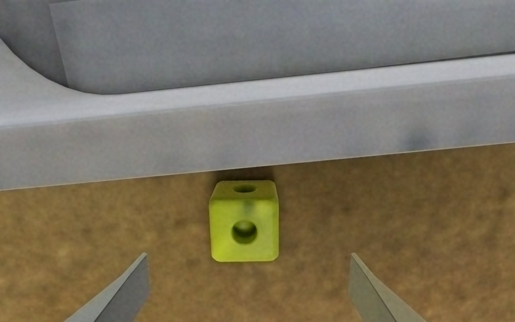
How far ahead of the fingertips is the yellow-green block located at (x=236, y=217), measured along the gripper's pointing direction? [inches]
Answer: roughly 1.0 inches
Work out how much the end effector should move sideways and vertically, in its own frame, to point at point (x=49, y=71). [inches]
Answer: left by 4.1 inches and up by 3.2 inches
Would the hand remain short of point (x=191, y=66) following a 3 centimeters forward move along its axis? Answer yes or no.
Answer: yes
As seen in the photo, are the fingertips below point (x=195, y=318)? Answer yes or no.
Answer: no
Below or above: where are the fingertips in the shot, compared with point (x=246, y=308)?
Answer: above
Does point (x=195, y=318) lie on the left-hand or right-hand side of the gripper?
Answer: left
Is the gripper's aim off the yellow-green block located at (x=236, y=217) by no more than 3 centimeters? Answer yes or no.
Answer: yes
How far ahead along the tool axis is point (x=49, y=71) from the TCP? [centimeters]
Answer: roughly 5.4 centimeters
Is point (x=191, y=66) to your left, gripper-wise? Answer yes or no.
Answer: yes
